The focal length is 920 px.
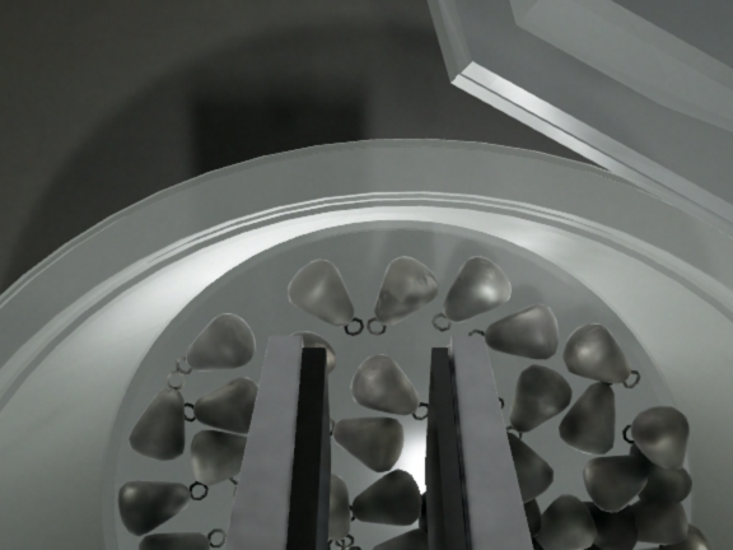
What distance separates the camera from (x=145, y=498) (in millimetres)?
147

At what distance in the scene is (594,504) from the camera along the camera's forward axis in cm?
15.1

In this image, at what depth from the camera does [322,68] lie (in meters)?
0.148

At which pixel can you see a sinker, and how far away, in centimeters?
(377, 372), 14.4 centimeters

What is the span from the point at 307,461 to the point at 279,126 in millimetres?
66

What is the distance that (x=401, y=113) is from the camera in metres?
0.149

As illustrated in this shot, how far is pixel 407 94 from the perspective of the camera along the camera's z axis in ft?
0.487

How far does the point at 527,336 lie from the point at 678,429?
0.092ft

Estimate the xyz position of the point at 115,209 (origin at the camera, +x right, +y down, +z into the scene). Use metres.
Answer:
(-0.041, -0.011, 0.151)

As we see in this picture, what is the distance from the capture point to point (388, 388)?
5.65 inches

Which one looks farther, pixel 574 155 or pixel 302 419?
pixel 574 155

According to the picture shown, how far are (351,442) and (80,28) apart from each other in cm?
7.9

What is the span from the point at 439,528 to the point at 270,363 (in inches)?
1.11

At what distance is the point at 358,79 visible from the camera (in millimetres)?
148

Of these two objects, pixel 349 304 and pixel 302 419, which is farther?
pixel 349 304

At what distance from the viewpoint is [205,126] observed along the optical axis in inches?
5.88

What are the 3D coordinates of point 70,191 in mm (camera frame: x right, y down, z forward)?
(-48, -14, 151)
